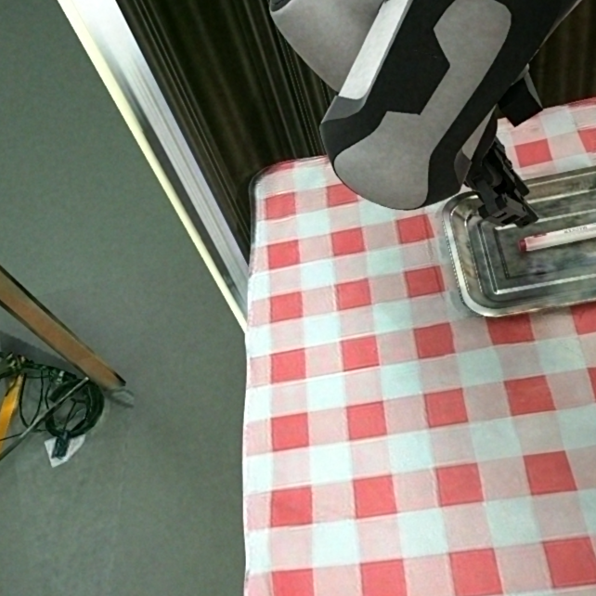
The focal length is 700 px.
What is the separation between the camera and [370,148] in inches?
16.32

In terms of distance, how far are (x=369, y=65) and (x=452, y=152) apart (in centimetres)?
8.4

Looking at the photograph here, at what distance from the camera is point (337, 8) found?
1.554ft

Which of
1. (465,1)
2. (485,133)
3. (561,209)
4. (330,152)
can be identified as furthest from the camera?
(561,209)

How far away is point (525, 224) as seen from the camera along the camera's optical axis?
0.686m

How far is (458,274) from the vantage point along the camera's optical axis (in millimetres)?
766

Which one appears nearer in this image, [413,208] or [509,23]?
[509,23]

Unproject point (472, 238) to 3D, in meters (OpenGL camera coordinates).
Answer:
(0.203, 0.069, -0.809)

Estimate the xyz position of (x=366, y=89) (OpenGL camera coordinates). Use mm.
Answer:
(40, 121, -409)

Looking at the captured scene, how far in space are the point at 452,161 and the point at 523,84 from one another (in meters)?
0.182

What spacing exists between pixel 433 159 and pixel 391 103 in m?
0.047

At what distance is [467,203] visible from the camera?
32.54 inches

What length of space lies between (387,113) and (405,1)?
0.099 m

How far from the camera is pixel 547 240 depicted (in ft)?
2.506

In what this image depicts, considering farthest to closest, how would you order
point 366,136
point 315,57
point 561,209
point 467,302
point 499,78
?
1. point 561,209
2. point 467,302
3. point 315,57
4. point 366,136
5. point 499,78

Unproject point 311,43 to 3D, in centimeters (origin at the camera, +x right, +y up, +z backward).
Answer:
(1.0, 18.0, -49.7)

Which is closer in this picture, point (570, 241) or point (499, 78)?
point (499, 78)

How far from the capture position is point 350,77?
0.444 metres

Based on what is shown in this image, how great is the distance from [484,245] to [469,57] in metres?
0.504

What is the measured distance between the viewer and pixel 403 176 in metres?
0.423

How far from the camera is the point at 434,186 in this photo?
42.9cm

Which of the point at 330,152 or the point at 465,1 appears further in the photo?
the point at 330,152

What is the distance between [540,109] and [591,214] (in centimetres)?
28.3
